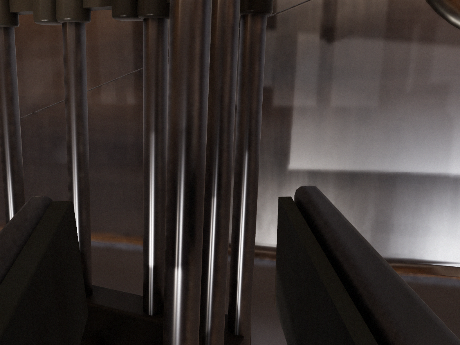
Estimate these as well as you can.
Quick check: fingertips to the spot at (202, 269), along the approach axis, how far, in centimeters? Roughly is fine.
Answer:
Ignoring sideways offset, the spot at (202, 269) is ahead of the fingertips along the gripper's pointing direction by 3 cm.
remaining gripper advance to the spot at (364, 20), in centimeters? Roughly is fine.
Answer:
To be level with the spot at (364, 20), the gripper must still advance 17 cm.
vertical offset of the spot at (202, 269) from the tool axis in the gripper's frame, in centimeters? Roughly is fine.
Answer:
The up/down offset of the spot at (202, 269) from the tool axis, in the gripper frame, is 2 cm down.
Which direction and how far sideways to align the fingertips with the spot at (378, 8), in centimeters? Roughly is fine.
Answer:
Lining my fingers up with the spot at (378, 8) takes a sideways move of 10 cm to the right.
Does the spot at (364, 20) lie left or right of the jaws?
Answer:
To center on the spot at (364, 20), the arm must translate right.
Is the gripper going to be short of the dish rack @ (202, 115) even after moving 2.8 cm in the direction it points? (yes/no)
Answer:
no
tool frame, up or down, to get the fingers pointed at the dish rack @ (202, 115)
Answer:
To aim directly at the dish rack @ (202, 115), the end effector must shift, in its own frame, up.
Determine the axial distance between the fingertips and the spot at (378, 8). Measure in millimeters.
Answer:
The axial distance from the jaws to the spot at (378, 8) is 172 mm.
